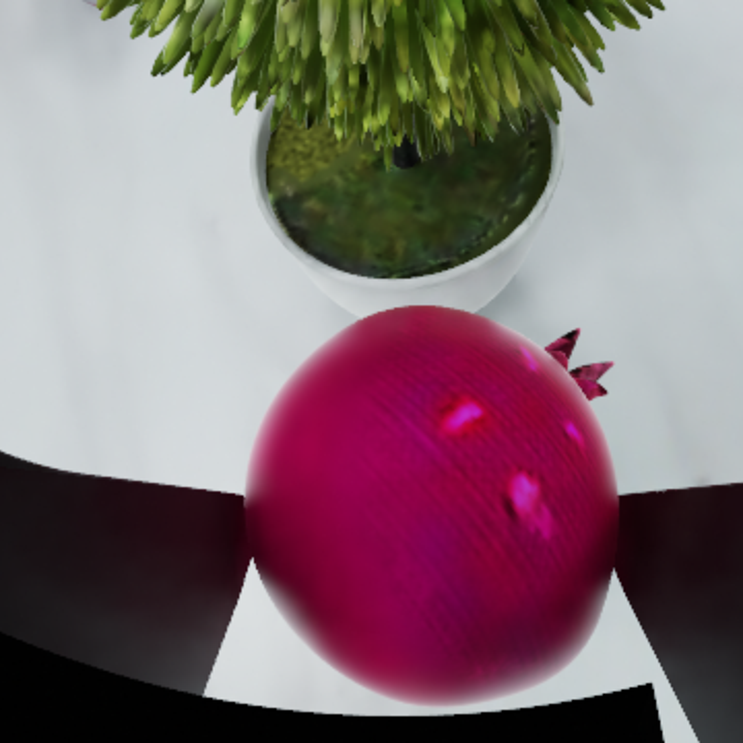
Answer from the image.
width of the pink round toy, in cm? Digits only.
6
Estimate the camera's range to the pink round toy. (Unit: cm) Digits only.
9
